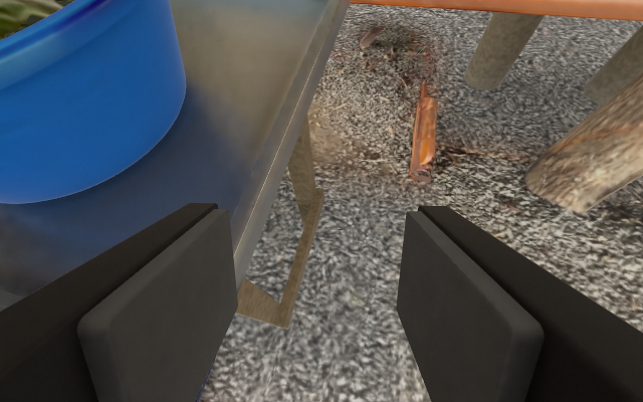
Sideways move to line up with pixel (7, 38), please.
14.4 cm left.
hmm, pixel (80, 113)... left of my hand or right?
Left.
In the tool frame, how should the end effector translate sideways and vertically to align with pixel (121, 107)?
14.5 cm left, 4.2 cm up.
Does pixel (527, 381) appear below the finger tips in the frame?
Yes.
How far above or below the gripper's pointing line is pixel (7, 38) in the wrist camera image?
6.8 cm up.
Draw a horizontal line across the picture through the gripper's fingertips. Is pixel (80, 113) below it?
No.
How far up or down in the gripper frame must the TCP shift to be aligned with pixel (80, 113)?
3.7 cm up.
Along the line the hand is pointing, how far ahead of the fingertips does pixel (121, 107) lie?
About 14.6 cm.
